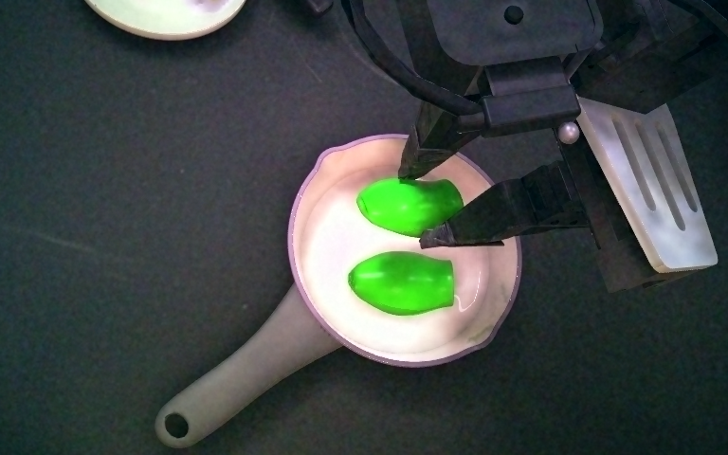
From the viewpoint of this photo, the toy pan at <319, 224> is 15.7 inches away.
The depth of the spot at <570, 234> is 17.8 inches.
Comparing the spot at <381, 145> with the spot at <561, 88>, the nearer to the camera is the spot at <561, 88>.
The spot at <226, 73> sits 16.8 inches from the camera.
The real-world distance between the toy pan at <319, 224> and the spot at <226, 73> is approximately 4.1 inches.
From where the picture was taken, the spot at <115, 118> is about 15.7 inches away.
